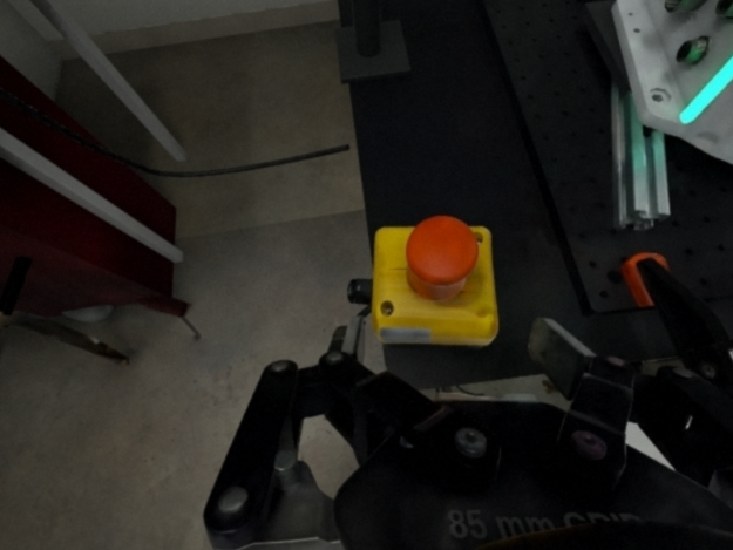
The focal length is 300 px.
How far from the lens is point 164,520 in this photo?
0.854 m

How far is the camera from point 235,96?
1468 mm

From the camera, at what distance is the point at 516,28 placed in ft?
1.108

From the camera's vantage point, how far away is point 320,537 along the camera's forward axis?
5.8 centimetres

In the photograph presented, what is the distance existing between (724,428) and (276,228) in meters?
1.223

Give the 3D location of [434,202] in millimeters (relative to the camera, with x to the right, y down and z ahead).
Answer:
(63, -64, 279)

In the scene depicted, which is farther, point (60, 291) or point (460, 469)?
point (60, 291)

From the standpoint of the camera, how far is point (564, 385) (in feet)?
0.386

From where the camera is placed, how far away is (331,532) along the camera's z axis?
60 mm

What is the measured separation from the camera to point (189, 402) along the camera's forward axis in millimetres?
974

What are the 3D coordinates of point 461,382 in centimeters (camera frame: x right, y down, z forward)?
(7.2, 8.2, 21.8)

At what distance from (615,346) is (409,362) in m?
0.156

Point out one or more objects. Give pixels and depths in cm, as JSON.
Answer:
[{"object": "yellow emergency stop box", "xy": [408, 292], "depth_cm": 18.5}]

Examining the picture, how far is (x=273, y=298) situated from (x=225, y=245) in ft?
0.970

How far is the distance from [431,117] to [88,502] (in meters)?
1.356

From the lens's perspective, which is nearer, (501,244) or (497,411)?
(497,411)

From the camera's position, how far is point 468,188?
0.282 meters
